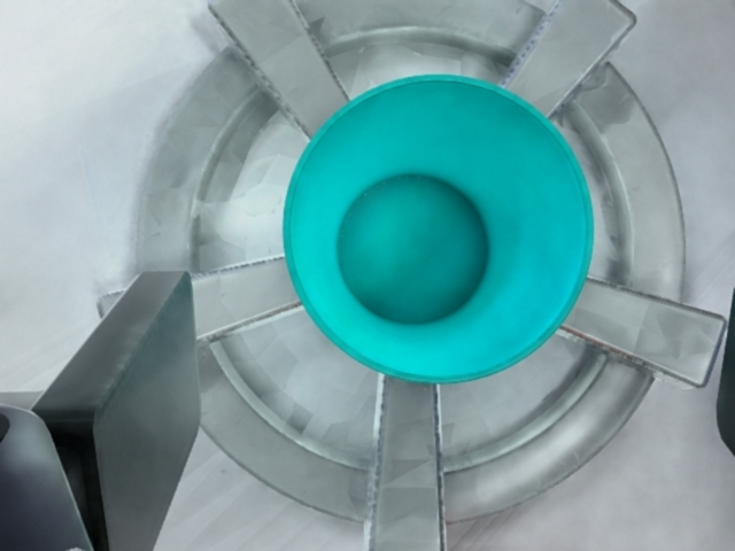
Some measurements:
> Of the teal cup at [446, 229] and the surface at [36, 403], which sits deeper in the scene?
The teal cup at [446, 229]
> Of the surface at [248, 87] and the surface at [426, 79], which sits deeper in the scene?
The surface at [248, 87]
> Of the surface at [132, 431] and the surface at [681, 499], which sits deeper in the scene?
The surface at [681, 499]
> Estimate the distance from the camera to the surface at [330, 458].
20.1 cm
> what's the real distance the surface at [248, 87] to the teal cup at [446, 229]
5.7 cm
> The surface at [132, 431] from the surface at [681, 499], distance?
17.2 cm
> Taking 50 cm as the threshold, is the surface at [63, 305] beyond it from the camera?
No
